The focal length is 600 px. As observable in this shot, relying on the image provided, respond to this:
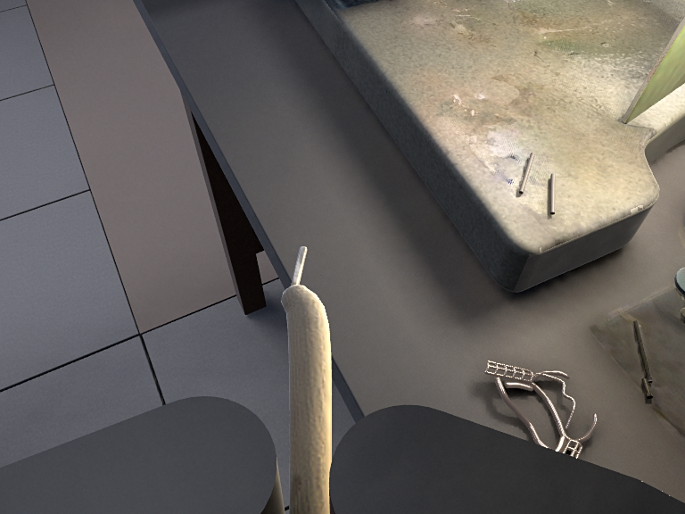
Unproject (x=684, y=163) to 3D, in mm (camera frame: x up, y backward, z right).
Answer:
(58, -382, 214)

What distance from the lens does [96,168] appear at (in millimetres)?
1350

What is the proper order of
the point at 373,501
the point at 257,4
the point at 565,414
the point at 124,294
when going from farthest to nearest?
the point at 124,294
the point at 257,4
the point at 565,414
the point at 373,501

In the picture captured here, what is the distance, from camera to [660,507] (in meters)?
0.086

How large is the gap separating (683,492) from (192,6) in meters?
0.463

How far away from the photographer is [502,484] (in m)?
0.088

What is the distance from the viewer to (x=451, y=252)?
34.2cm

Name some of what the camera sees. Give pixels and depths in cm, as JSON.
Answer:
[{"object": "beige rounded stick", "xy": [314, 364], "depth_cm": 13.2}]

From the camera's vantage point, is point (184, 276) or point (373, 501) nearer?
point (373, 501)

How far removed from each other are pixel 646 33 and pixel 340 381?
29.6cm

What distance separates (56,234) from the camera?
1.242 meters

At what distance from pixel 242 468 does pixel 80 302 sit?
1.165 meters

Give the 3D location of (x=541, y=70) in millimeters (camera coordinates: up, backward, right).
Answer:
(113, -368, 121)

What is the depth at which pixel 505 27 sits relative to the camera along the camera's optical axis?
15.52 inches

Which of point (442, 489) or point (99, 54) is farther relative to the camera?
point (99, 54)

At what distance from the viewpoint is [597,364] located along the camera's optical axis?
302 millimetres

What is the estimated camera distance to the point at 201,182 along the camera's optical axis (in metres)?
1.324

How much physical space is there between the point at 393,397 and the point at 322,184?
0.144m
